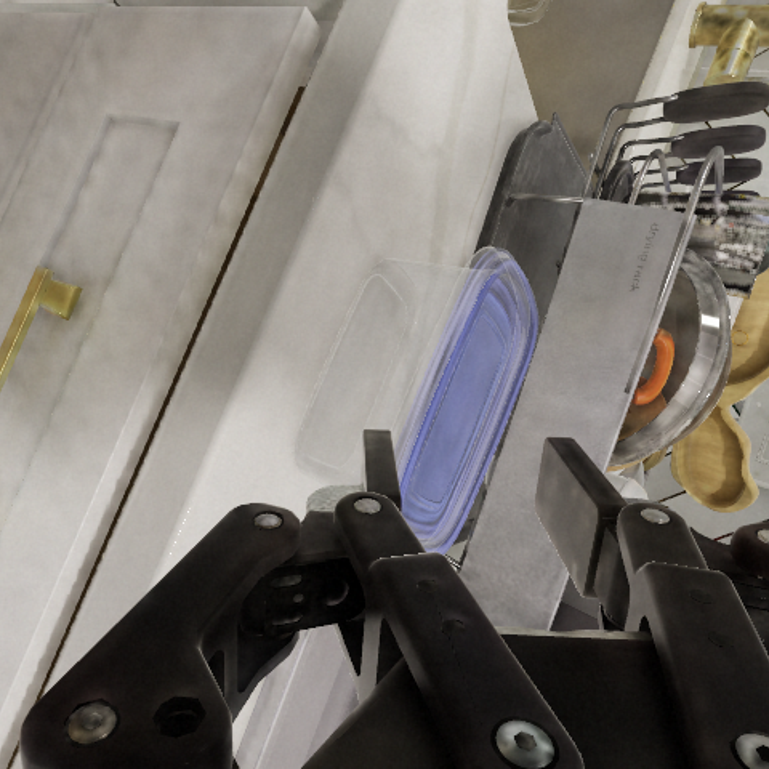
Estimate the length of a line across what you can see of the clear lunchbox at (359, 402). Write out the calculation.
Actual size ≈ 12.4 cm
Opposite edges: (320, 483), (428, 262)
Size in pixels = √((428 - 320)² + (483 - 262)²) = 246 px
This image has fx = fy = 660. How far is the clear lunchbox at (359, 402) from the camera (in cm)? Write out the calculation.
Distance = focal length · actual size / size in pixels = 660 · 12.4 / 246 = 33.3 cm
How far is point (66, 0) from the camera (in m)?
0.485
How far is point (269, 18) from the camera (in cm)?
35.9
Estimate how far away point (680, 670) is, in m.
0.081
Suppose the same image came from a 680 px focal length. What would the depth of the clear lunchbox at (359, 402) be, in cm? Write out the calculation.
Distance = focal length · actual size / size in pixels = 680 · 12.4 / 246 = 34.3 cm
